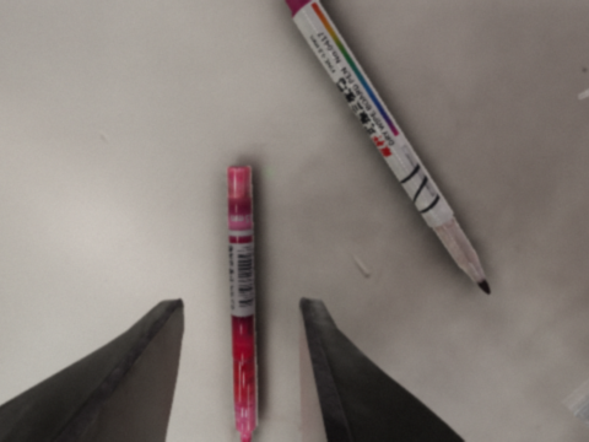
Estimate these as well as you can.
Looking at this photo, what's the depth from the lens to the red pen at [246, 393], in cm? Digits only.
17.1
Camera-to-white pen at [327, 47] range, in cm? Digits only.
15.0
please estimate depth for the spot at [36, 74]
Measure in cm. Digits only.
16.0
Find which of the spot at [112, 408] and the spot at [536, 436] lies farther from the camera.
spot at [536, 436]
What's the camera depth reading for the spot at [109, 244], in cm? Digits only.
17.1
